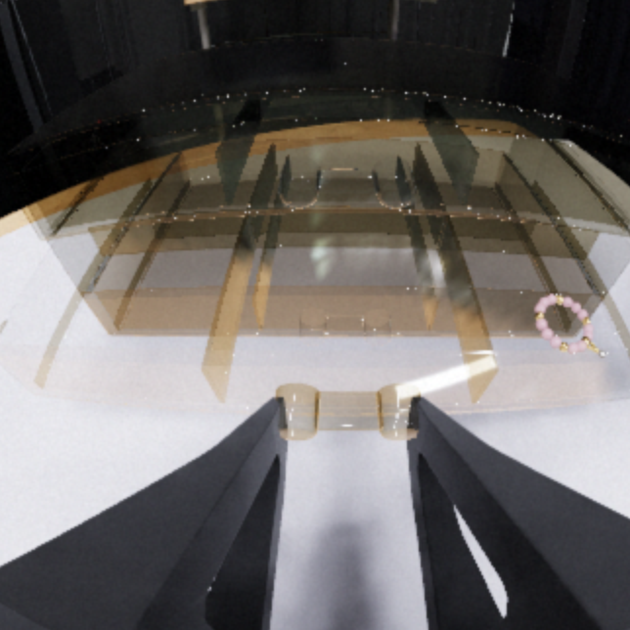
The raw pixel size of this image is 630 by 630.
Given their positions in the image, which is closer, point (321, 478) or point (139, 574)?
point (139, 574)

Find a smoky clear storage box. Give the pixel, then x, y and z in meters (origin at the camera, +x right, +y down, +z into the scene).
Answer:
(180, 179), at (-0.039, -0.039, 0.096)

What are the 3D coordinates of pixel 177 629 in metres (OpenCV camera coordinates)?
(-0.015, 0.031, 0.025)

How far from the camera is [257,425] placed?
6.8 centimetres

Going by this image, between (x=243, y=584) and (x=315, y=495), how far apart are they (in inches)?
2.23

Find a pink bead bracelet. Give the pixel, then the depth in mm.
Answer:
[544,333], 105 mm

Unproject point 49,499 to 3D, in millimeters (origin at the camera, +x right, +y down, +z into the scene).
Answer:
(-113, 75, 111)

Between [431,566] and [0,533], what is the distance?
6.84 inches

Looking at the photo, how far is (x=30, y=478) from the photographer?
4.57 inches

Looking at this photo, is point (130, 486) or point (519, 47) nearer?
point (130, 486)

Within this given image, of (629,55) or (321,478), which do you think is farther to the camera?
(629,55)

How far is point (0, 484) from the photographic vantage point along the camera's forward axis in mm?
113

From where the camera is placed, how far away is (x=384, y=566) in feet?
0.32

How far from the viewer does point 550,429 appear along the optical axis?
0.12 metres

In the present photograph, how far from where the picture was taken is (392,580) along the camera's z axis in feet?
0.31

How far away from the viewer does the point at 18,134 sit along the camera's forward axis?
96.2 cm

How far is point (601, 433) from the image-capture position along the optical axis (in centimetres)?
11.7

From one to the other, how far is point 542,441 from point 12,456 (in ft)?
0.77

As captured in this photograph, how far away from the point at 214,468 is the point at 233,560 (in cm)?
3.3
